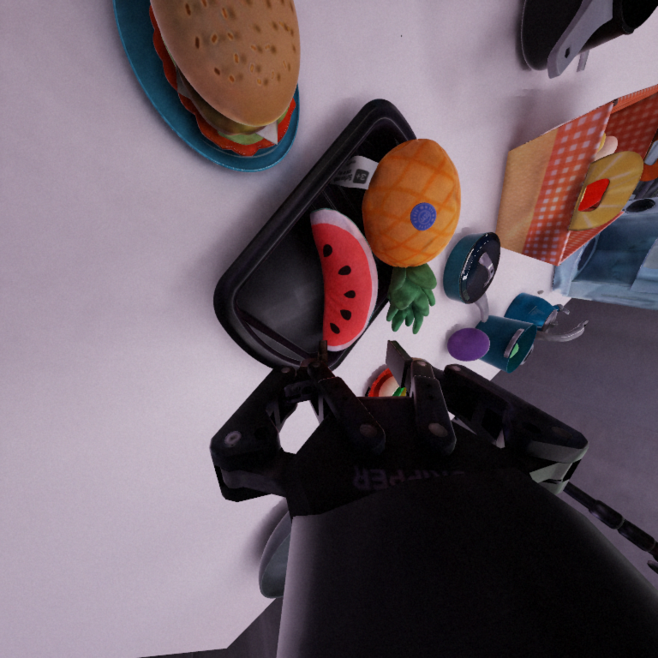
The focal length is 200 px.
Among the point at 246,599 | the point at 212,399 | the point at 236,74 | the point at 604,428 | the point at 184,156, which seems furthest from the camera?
the point at 604,428

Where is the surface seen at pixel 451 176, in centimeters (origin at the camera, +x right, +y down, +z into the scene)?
(9.0, -11.1, 14.4)

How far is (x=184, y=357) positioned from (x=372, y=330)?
0.727 feet

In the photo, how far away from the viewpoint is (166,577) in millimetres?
251

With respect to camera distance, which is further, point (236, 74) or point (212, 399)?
point (212, 399)

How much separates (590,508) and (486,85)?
2.480 ft

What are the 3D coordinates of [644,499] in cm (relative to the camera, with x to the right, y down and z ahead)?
(102.0, 55.2, 63.9)

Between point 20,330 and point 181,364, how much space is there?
0.087 meters

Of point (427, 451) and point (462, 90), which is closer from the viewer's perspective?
point (427, 451)

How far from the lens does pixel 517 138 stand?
0.996ft

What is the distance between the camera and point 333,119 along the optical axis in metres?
0.171

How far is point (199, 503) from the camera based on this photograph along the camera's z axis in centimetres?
23.7

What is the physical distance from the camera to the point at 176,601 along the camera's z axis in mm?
274

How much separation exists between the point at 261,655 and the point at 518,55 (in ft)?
5.148

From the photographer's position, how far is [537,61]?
0.243m

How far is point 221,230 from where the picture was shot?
0.158m

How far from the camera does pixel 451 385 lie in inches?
4.55

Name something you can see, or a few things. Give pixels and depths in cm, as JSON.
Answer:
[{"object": "round pan", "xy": [475, 285], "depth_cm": 32.0}, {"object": "blue kettle", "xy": [534, 310], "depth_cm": 47.9}, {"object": "purple toy vegetable", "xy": [478, 346], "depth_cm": 36.9}, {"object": "pineapple toy", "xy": [420, 210], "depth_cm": 15.1}, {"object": "red watermelon toy", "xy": [343, 324], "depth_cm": 19.5}, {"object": "red checkered basket", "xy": [541, 171], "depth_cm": 27.4}]
